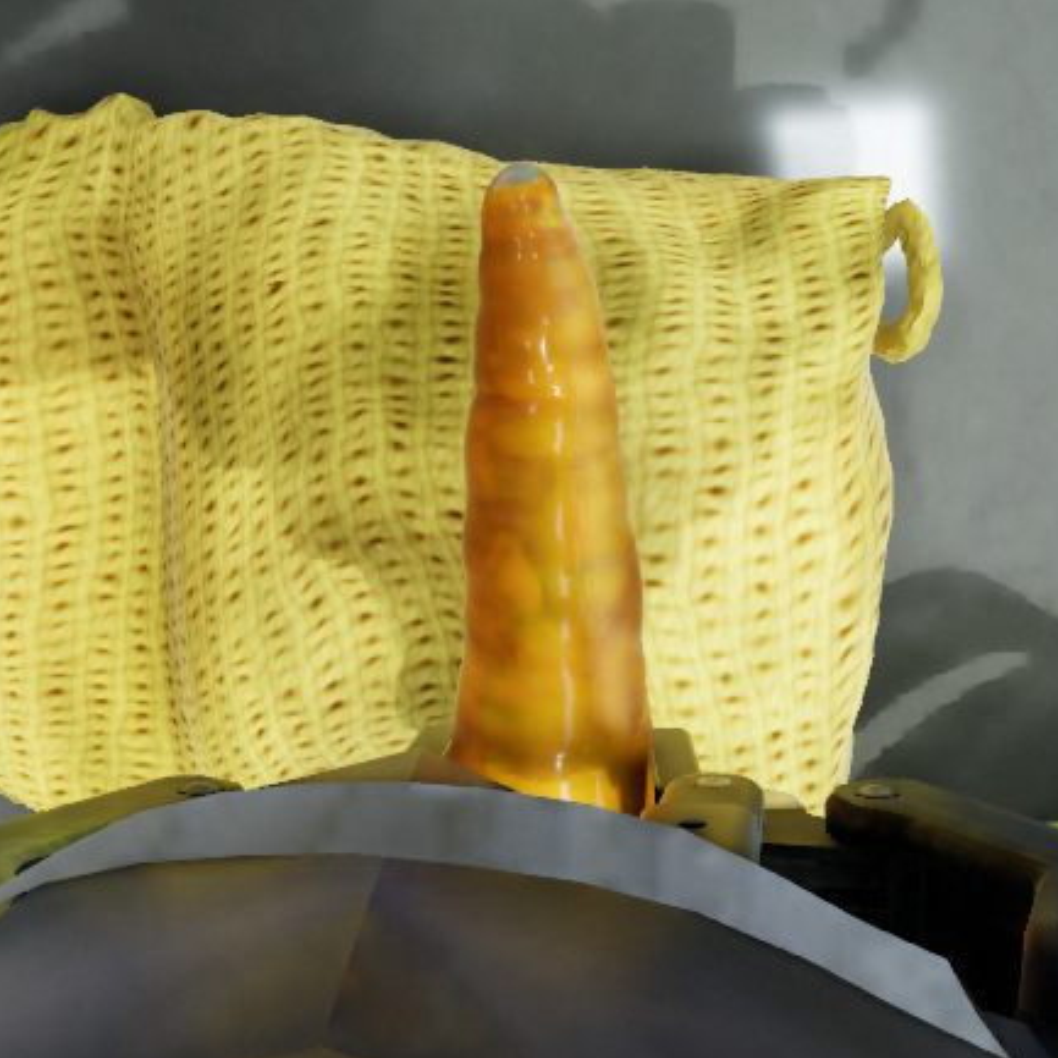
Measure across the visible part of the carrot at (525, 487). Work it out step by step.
Real size ≈ 2.2 cm
Opposite edges: (464, 484), (627, 492)
Size in pixels = √((627 - 464)² + (492 - 484)²) = 163 px
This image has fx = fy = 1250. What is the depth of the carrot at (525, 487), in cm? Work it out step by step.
Distance = focal length · real size / size in pixels = 1250 · 2.2 / 163 = 16.9 cm
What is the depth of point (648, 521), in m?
0.21
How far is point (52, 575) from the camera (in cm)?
25.6
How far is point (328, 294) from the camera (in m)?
0.22
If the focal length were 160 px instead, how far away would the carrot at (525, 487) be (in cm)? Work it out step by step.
Distance = focal length · real size / size in pixels = 160 · 2.2 / 163 = 2.2 cm
